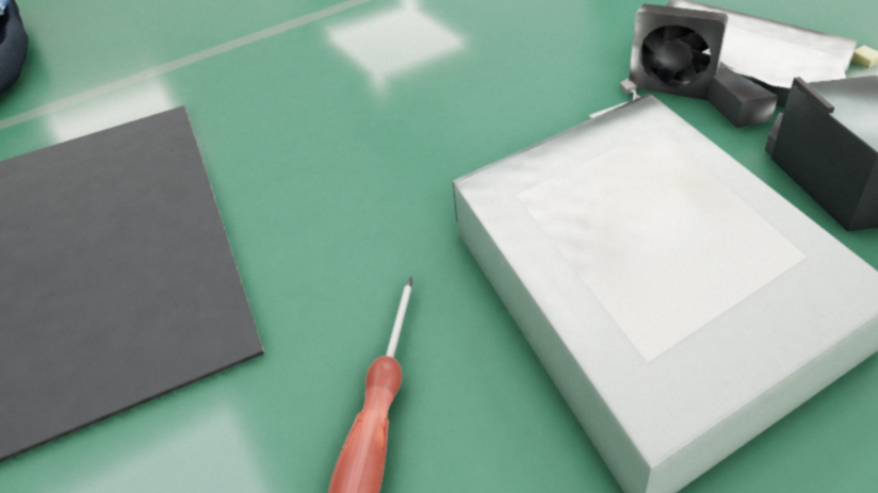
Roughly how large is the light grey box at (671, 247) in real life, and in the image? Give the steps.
Physical size ≈ 19.7 cm
Endpoints: (590, 119), (781, 418)
Size in the image = √((781 - 590)² + (418 - 119)²) = 355 px
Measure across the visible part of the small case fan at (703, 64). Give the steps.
Physical size ≈ 6.6 cm
Endpoints: (691, 97), (724, 14)
Size in the image = √((724 - 691)² + (97 - 14)²) = 89 px
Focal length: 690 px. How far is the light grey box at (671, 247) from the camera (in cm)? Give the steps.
Depth = focal length × physical size / size in the image = 690 × 19.7 / 355 = 38.3 cm
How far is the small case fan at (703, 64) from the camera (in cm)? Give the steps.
Depth = focal length × physical size / size in the image = 690 × 6.6 / 89 = 51.2 cm
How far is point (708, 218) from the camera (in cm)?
35.4
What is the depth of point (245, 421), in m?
0.338
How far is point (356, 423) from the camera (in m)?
0.315
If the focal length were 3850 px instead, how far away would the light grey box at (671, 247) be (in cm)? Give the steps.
Depth = focal length × physical size / size in the image = 3850 × 19.7 / 355 = 213.6 cm
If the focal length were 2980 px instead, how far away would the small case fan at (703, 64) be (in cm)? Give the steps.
Depth = focal length × physical size / size in the image = 2980 × 6.6 / 89 = 221.0 cm
